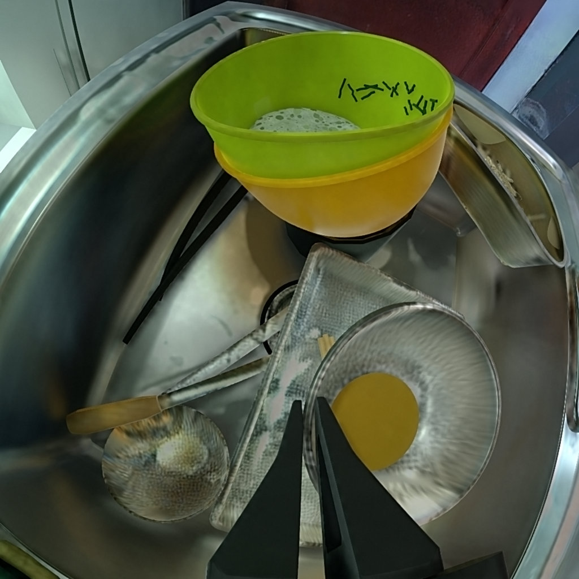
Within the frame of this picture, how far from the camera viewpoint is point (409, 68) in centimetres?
20.4

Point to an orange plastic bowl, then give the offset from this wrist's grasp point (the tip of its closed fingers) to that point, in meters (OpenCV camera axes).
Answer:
(402, 178), offset (0.070, -0.125, 0.064)

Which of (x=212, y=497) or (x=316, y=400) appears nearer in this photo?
(x=316, y=400)

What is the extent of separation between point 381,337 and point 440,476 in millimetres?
92

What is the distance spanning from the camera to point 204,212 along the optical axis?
33.5cm

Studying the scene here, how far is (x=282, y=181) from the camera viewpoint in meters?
0.178

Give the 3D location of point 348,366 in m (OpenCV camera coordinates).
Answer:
(0.034, 0.044, 0.159)

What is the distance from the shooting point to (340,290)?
12.70 inches

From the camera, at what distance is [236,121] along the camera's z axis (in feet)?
0.855

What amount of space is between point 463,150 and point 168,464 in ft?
1.420

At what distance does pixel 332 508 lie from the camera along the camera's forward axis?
0.274ft

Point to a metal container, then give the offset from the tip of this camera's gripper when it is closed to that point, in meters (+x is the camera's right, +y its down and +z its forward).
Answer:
[463, 164], offset (0.168, -0.175, 0.120)

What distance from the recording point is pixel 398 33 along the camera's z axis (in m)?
0.639

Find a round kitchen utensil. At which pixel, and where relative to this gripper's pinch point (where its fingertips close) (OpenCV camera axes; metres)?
(161, 449), offset (-0.141, 0.118, 0.133)

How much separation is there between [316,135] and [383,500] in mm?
158

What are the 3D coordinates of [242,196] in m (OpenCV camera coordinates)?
(-0.060, -0.119, 0.350)

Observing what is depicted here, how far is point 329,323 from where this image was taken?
308 millimetres

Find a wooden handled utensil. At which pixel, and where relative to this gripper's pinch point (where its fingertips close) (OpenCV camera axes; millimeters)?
(148, 406), offset (-132, 55, 105)

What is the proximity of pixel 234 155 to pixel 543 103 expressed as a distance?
1.284 meters

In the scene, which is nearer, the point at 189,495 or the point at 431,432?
the point at 431,432

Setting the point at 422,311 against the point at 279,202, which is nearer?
the point at 422,311
